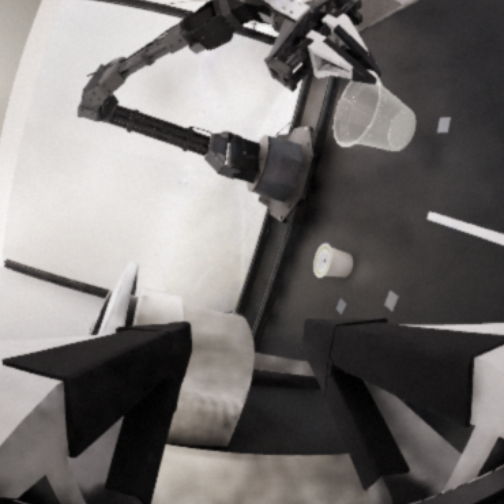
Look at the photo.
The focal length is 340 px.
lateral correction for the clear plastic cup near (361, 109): right
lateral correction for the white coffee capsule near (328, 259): right
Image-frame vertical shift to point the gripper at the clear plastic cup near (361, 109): up
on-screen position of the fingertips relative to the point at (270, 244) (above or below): below
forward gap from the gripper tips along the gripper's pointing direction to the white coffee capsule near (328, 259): 34.8 centimetres
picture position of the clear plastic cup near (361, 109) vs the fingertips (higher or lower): higher
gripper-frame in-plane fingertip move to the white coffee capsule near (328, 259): right 14.0 centimetres and down 6.4 centimetres
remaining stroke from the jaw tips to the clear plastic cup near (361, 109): 31.2 centimetres
